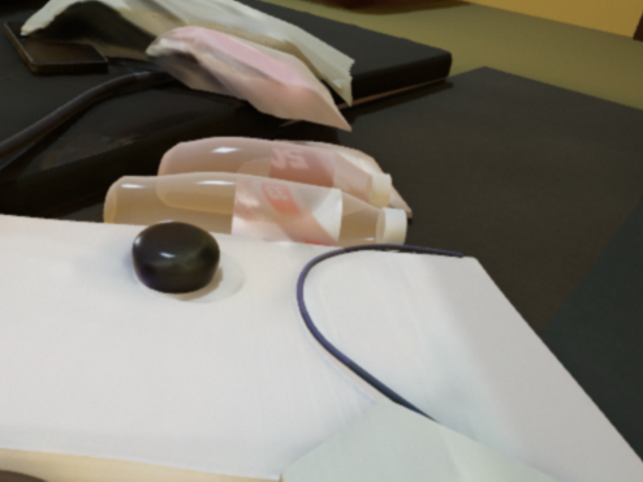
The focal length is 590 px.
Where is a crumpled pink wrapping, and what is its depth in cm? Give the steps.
Position in the image: (178, 55)
Edges: (151, 41), (334, 102)
Apparent size = √((334 − 151)² + (102 − 41)²) = 193 px
Actual size ≈ 18.6 cm
Distance from the camera = focal length × actual size ÷ apparent size = 590 × 18.6 ÷ 193 = 56.9 cm
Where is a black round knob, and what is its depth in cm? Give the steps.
Position in the image: (173, 249)
Edges: (131, 257), (219, 257)
Apparent size = 219 − 131 = 88 px
Actual size ≈ 5.0 cm
Distance from the camera = focal length × actual size ÷ apparent size = 590 × 5.0 ÷ 88 = 33.5 cm
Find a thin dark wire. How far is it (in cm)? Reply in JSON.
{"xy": [404, 403], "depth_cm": 26.7}
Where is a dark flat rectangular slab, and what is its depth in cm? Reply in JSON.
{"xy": [50, 59], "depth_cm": 57.8}
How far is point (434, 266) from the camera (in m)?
0.384
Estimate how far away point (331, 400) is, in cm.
27.3
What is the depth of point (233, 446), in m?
0.246
